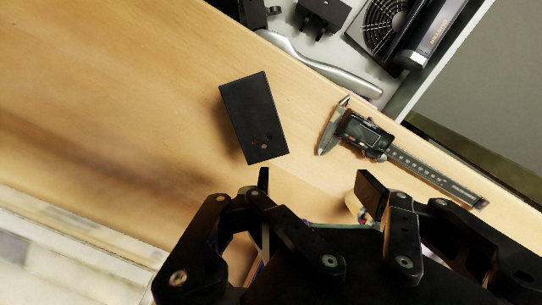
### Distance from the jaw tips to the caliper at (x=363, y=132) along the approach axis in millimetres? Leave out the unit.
69

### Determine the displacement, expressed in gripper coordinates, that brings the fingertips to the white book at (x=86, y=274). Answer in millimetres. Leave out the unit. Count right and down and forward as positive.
[-247, 141, 24]

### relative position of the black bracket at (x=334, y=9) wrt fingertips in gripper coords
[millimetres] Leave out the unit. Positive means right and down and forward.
[61, -168, 203]

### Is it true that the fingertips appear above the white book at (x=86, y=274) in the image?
yes

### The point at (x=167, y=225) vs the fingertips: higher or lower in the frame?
lower

